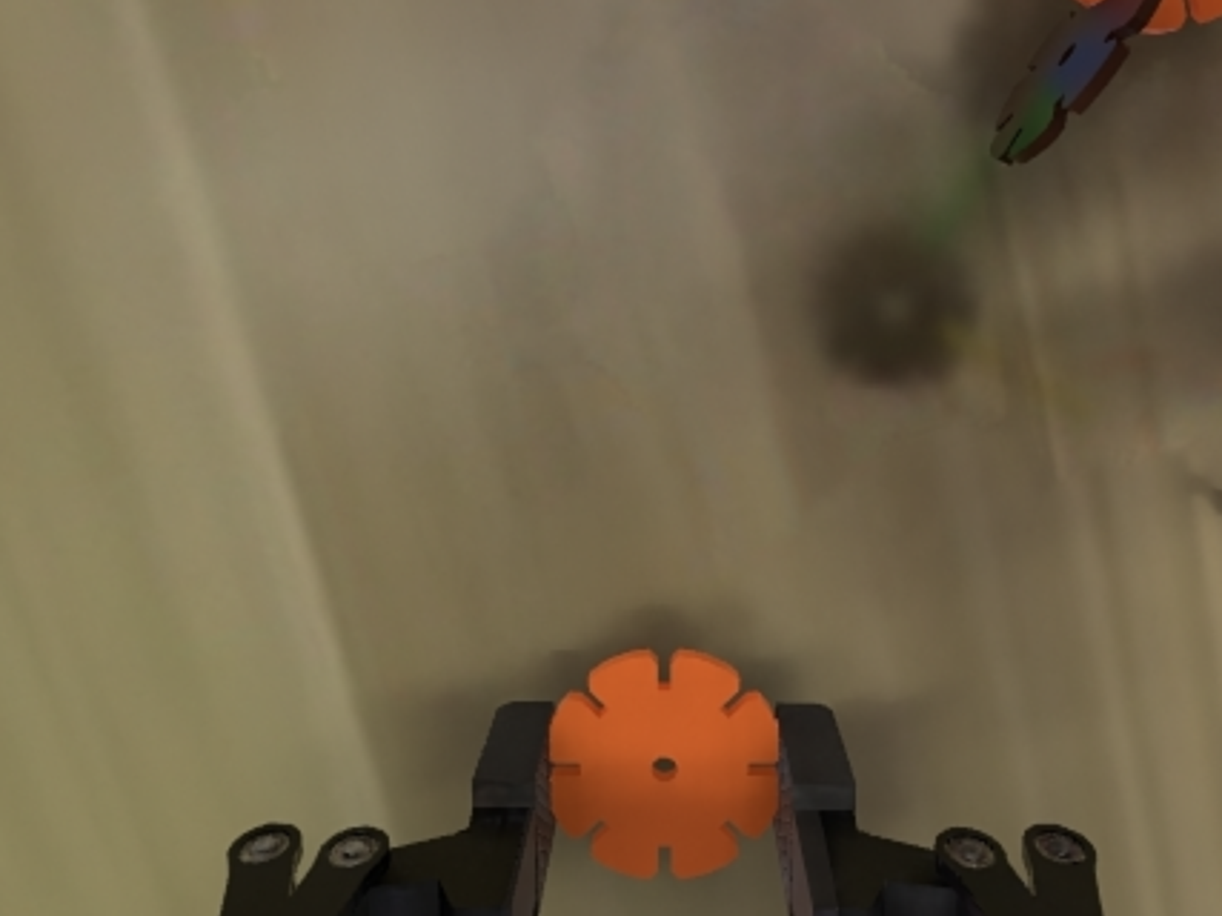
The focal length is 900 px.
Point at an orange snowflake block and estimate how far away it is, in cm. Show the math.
Pixel: (642, 802)
Edges: (553, 764), (775, 764)
Span in the image = 775 - 553 = 222 px
Physical span: about 3.0 cm
Distance from the camera = focal length * physical span / span in the image = 900 * 3.0 / 222 = 12.2 cm
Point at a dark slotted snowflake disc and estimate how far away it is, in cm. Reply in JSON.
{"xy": [1037, 118], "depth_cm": 11.9}
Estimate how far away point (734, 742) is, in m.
0.12
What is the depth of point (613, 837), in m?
0.12
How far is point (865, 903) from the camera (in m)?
0.09
